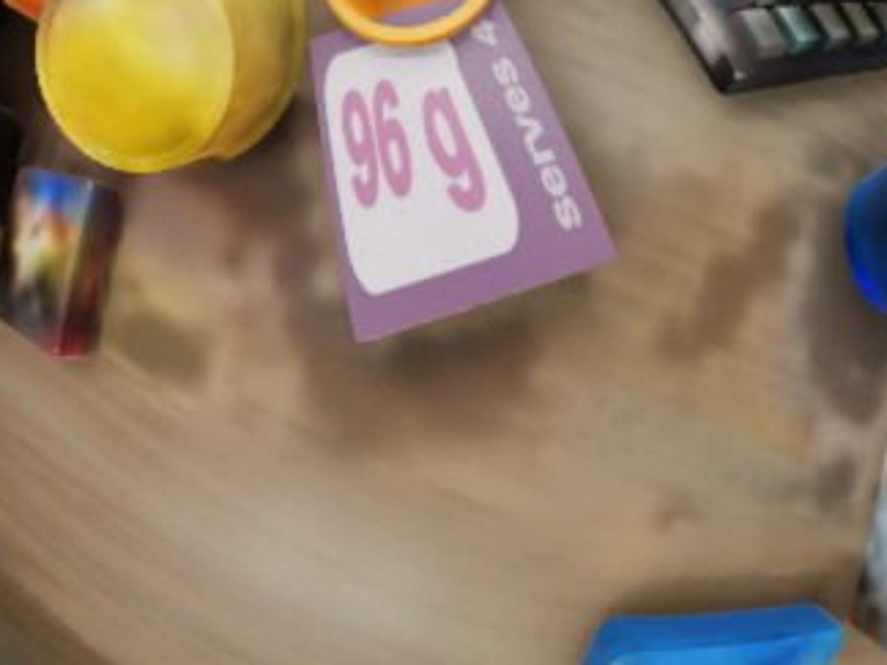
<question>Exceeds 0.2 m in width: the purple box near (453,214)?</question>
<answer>no</answer>
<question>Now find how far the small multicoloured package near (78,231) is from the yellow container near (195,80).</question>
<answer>0.092 m</answer>
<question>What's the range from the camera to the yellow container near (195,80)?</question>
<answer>0.121 m</answer>
